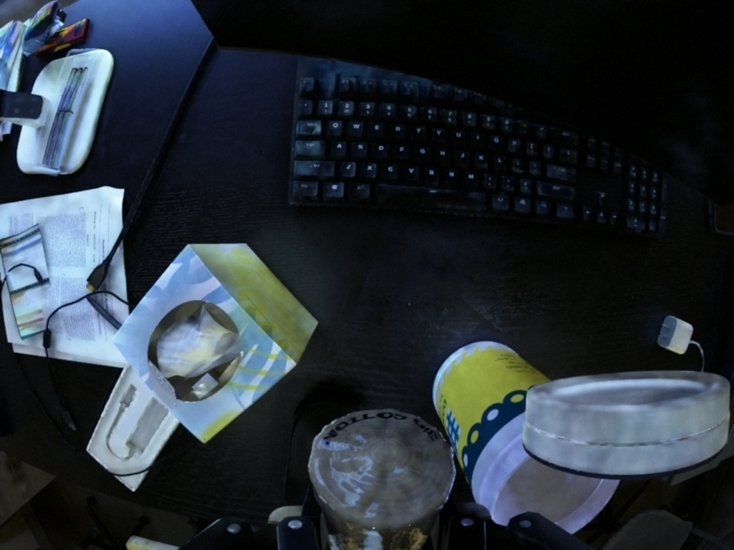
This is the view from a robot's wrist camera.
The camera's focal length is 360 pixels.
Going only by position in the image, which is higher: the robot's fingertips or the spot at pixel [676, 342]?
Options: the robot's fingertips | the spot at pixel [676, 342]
the spot at pixel [676, 342]
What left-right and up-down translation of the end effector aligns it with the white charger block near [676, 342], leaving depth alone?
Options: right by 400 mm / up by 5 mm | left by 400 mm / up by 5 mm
right by 400 mm / up by 5 mm
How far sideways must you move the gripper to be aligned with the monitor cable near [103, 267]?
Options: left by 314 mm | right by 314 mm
left by 314 mm
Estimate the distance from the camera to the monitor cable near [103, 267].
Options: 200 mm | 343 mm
343 mm
